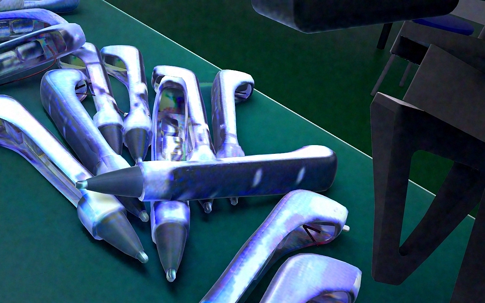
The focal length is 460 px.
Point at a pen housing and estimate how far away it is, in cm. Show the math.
Location: (256, 170)
Endpoints: (205, 159), (208, 198)
Apparent size = √((208 - 205)² + (198 - 159)²) = 39 px
Real size ≈ 2.3 cm
Depth = focal length · real size / apparent size = 460 · 2.3 / 39 = 27.1 cm
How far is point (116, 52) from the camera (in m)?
0.419
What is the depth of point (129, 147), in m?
0.312
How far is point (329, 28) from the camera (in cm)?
10.5
